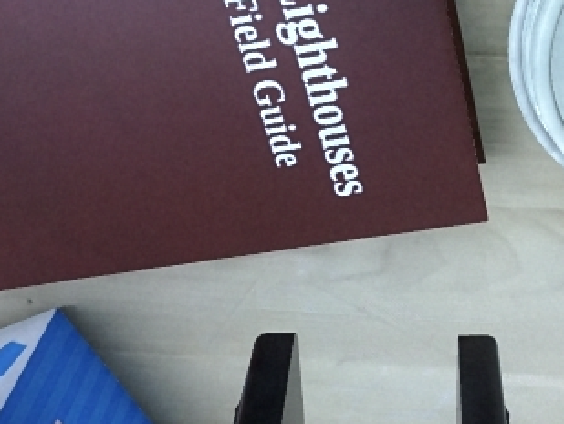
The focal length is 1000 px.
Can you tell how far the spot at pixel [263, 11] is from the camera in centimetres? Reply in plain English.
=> Seen from the camera, the spot at pixel [263, 11] lies at a depth of 30.6 centimetres.
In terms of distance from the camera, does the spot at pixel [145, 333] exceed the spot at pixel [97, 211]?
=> Yep.
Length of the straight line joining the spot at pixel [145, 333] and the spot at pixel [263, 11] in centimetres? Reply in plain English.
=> Between the spot at pixel [145, 333] and the spot at pixel [263, 11], the distance is 18.3 centimetres.
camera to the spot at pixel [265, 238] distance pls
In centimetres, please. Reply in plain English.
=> As far as I can tell, the spot at pixel [265, 238] is 35.6 centimetres from the camera.
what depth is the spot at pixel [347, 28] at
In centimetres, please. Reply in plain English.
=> The distance from the camera to the spot at pixel [347, 28] is 30.5 centimetres.
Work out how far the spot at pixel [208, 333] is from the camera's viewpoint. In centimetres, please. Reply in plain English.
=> The spot at pixel [208, 333] lies at roughly 43.6 centimetres from the camera.
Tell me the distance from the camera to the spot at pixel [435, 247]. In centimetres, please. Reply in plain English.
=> The image puts the spot at pixel [435, 247] at a depth of 39.3 centimetres.
